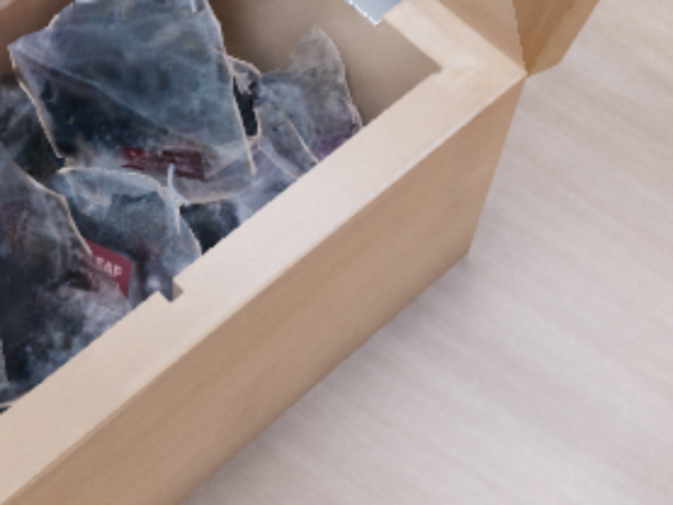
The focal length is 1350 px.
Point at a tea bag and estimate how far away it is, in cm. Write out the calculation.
Location: (151, 110)
Edges: (34, 102), (225, 49)
Apparent size = √((225 − 34)² + (102 − 49)²) = 198 px
Real size ≈ 3.9 cm
Depth = focal length × real size ÷ apparent size = 1350 × 3.9 ÷ 198 = 26.6 cm
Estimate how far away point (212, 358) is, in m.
0.24
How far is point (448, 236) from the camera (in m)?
0.29
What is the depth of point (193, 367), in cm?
23.2
